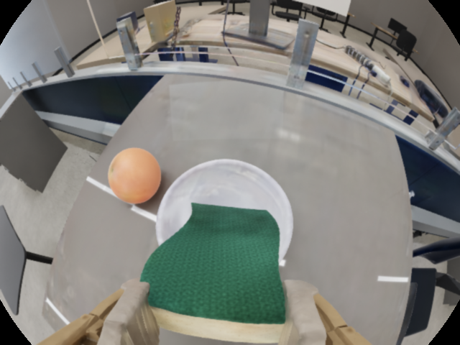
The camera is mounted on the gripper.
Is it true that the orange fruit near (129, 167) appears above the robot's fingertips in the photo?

Yes.

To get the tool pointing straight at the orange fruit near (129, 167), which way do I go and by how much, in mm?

Left 111 mm, up 76 mm.

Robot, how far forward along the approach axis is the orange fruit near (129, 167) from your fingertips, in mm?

105 mm.

